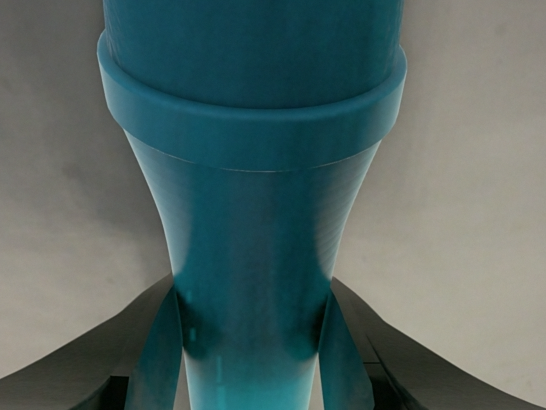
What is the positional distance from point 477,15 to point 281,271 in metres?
0.072

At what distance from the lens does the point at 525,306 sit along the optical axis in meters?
0.185

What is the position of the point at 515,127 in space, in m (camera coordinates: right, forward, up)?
(0.061, 0.145, 0.019)

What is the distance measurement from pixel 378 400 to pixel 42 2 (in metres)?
0.104

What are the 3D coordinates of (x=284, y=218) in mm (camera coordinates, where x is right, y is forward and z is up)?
(2, 93, -2)

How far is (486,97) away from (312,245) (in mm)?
66

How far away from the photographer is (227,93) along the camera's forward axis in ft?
0.247

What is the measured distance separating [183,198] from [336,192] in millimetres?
25

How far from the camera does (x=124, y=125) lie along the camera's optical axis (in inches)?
3.40

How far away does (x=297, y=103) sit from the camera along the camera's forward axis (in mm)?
77

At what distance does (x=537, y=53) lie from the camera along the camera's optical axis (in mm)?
133

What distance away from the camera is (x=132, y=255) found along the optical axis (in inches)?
6.60

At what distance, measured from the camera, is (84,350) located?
0.091 m

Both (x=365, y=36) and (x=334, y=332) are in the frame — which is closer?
(x=365, y=36)

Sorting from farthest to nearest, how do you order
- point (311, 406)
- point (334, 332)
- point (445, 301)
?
point (311, 406)
point (445, 301)
point (334, 332)

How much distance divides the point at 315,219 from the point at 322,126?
0.023 m

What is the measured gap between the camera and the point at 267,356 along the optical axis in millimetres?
126

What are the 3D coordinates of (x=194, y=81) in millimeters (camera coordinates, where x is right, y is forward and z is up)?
(-10, 75, 16)

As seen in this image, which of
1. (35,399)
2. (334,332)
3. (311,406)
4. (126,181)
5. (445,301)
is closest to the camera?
(35,399)

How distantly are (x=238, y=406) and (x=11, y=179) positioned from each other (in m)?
0.082

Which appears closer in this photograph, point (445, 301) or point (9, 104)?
point (9, 104)

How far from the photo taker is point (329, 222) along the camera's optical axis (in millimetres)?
102

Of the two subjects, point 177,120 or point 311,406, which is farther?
point 311,406
